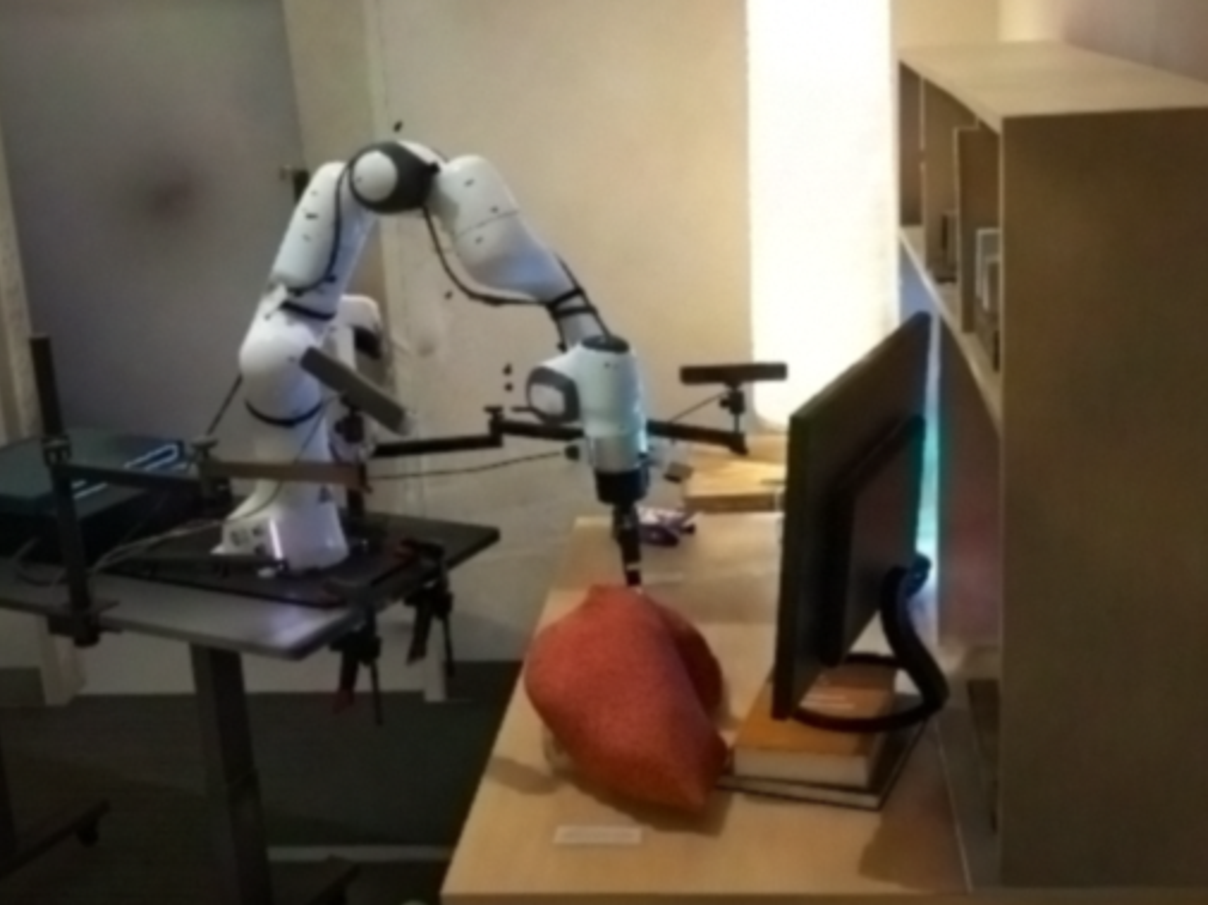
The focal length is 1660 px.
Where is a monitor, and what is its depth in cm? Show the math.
Position in the image: (874, 439)
Edges: (859, 359), (859, 732)
Span in the image = 732 - 359 = 373 px
Real span ≈ 42.5 cm
Depth = focal length · real span / span in the image = 1660 · 42.5 / 373 = 189.1 cm
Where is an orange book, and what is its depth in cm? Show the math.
Position in the image: (812, 762)
Edges: (746, 717), (873, 780)
Span in the image = √((873 - 746)² + (780 - 717)²) = 142 px
Real span ≈ 16.5 cm
Depth = focal length · real span / span in the image = 1660 · 16.5 / 142 = 192.9 cm
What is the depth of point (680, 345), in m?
3.68
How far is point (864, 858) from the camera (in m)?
1.75
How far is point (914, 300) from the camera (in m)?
2.71
